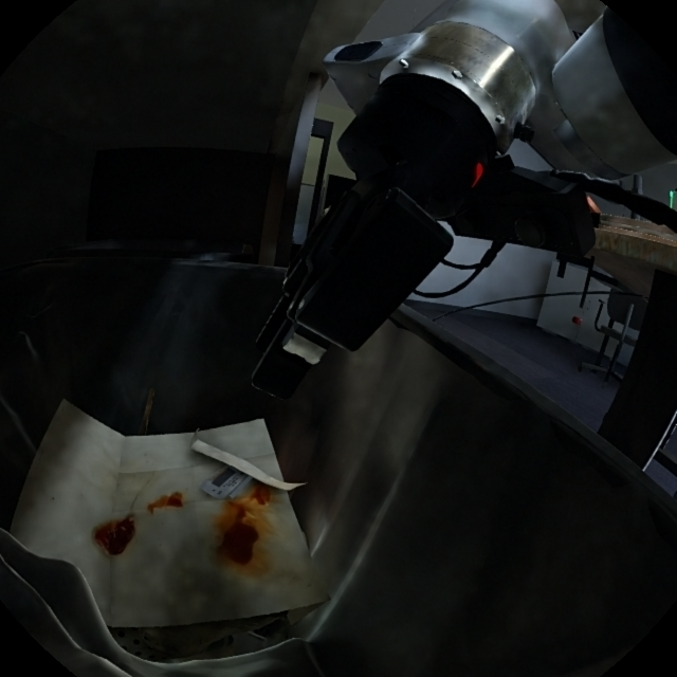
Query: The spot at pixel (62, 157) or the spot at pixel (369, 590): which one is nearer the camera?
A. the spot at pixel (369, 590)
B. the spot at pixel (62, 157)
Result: A
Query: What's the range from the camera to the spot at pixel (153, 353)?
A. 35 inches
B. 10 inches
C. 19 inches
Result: B
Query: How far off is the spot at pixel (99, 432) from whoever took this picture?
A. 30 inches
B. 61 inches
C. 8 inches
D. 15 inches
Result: C
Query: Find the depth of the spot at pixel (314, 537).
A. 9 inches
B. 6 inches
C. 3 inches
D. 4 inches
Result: A
